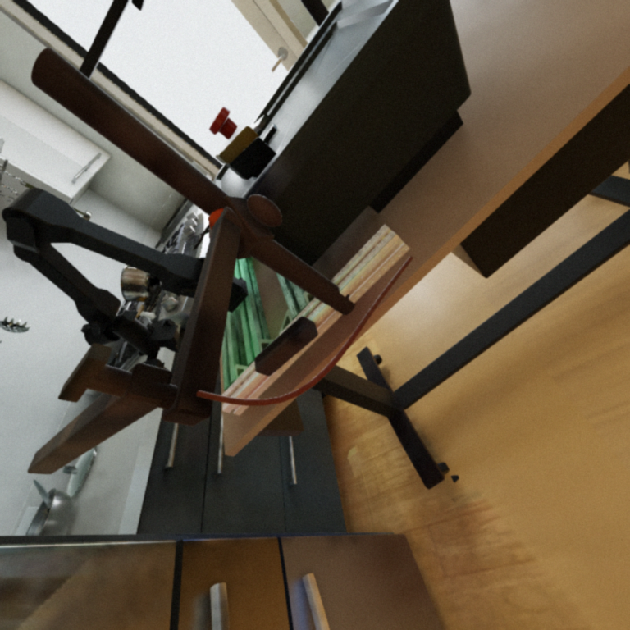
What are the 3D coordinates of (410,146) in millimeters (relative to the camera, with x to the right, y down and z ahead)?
(140, -247, 436)

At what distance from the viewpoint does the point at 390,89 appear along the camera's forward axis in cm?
37.4

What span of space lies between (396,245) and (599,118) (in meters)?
0.357

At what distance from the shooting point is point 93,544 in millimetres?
460

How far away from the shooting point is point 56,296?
148.6cm

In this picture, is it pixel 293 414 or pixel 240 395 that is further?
pixel 293 414

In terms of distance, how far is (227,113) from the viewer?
1.352ft

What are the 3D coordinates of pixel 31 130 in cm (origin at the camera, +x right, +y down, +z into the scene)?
(-148.8, -97.1, 156.4)

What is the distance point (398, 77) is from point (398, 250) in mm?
210

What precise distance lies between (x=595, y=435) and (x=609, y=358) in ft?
0.765

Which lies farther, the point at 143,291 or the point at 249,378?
the point at 143,291

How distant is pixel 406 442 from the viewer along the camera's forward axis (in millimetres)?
1076

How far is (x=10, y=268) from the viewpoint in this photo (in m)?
1.405

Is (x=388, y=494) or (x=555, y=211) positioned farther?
(x=388, y=494)

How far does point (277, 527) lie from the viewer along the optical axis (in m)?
0.952

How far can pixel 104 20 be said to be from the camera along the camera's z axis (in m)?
0.774

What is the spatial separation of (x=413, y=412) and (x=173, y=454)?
911 millimetres
